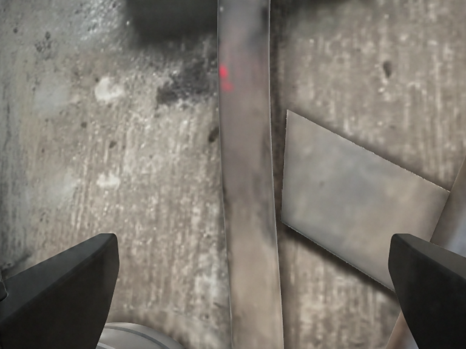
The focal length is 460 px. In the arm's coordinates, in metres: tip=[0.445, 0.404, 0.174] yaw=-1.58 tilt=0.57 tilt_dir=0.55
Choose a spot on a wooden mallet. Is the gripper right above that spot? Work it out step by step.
Wooden mallet: pixel (250, 255)
Spot straight below the gripper: (335, 243)
Gap right in the image ≈ -0.052 m
Gap up in the image ≈ -0.007 m
Image right, in the arm's axes = (cos(yaw), sin(yaw)) = (cos(-1.58), sin(-1.58)) = (-0.009, -1.000)
Image up, in the arm's axes = (-sin(yaw), cos(yaw)) = (1.000, -0.009)
Move = gap right * image right + gap up * image up = -0.052 * (-0.009, -1.000) + (-0.007) * (1.000, -0.009) = (-0.007, 0.052) m
New position = tip + move = (0.445, 0.404) + (-0.007, 0.052) = (0.438, 0.456) m
Length of the move = sqrt((-0.007)^2 + 0.052^2) = 0.052 m
Lined up (within 0.02 m)? 0.052 >= 0.02, so no
